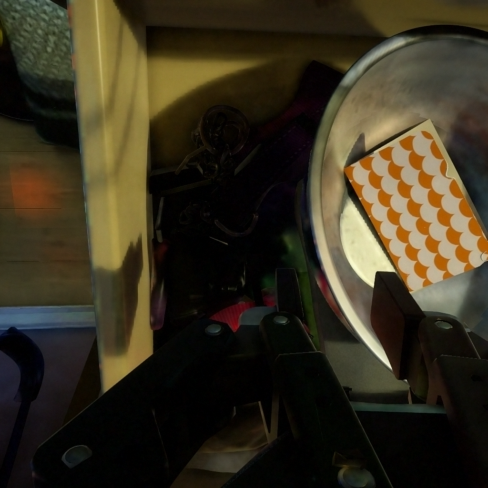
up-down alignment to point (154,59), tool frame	8.8 cm up.
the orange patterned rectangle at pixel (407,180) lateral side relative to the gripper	Right.
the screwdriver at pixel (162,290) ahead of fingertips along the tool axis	12.9 cm.
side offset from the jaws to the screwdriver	9.6 cm left.
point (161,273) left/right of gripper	Left.
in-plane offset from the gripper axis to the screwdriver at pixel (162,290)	9.6 cm left; 6.3 cm down.
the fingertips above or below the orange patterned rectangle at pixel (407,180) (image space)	Below.
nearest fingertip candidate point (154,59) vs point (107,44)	Point (107,44).
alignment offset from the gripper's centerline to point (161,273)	9.6 cm left; 5.1 cm down.
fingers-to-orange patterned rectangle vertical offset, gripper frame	1.8 cm up.
